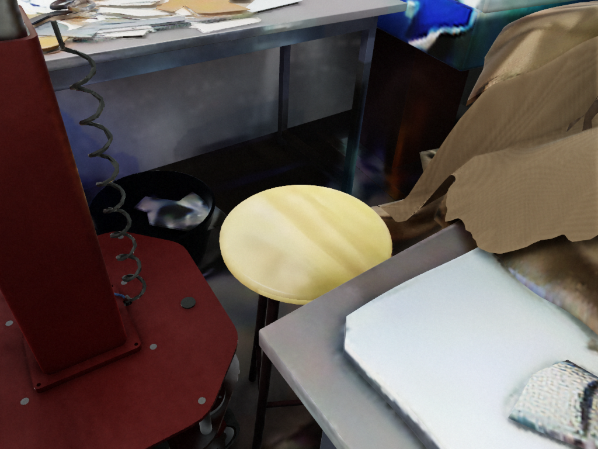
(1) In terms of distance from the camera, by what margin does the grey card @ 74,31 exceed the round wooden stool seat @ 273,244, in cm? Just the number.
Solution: 25.6
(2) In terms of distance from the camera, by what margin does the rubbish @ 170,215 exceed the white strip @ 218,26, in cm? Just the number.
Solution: 26.5
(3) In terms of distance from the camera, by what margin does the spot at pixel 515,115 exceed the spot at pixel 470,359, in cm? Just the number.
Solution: 25.8
